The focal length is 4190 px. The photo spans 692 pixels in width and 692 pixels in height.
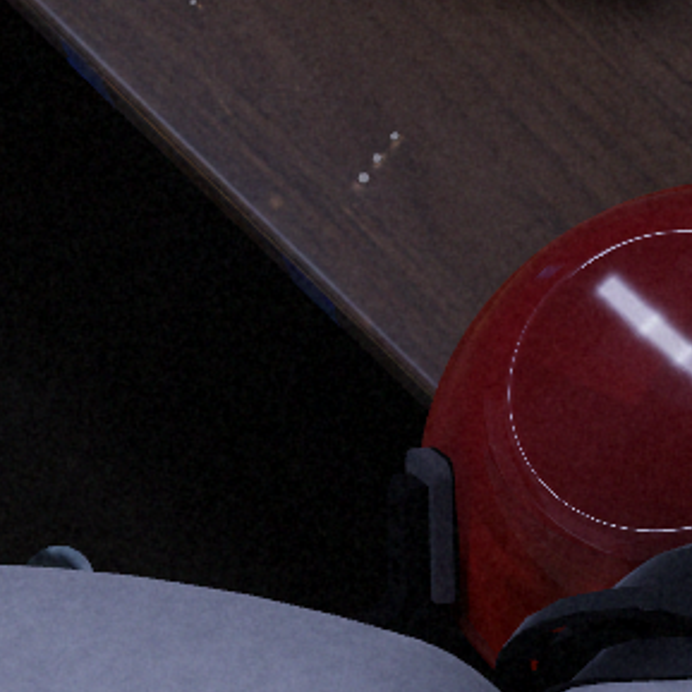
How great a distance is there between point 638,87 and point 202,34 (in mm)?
131

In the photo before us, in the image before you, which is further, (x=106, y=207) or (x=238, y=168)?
(x=106, y=207)

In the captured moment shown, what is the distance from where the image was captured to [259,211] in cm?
123.0

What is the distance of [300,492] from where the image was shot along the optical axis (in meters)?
2.110

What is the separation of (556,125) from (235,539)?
897mm

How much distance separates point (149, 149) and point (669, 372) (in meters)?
1.134

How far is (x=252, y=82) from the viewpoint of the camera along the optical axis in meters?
1.242

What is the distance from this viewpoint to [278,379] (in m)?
2.129

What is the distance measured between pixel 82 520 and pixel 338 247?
90.7 cm

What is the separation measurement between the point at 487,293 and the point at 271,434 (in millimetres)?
909

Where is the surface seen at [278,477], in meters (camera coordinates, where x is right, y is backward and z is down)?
(-0.034, -2.114, 0.066)

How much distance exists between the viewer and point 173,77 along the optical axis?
1245 millimetres

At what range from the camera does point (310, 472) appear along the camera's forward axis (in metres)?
2.113

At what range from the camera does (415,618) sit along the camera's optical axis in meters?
1.094

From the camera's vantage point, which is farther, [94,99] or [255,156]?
[94,99]

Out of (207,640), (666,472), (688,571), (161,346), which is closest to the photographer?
(207,640)

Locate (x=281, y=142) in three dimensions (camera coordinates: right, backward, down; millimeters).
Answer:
(-19, -1236, -60)

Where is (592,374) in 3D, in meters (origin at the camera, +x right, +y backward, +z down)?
(0.063, -1.064, 0.007)

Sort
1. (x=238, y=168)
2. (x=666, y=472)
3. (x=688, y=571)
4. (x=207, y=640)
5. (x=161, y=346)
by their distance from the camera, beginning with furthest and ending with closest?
1. (x=161, y=346)
2. (x=238, y=168)
3. (x=666, y=472)
4. (x=688, y=571)
5. (x=207, y=640)

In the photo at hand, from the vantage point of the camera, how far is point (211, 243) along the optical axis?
2.154m

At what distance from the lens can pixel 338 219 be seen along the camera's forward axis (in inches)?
48.32

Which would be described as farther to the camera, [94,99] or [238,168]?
[94,99]

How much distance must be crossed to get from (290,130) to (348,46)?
0.102 ft
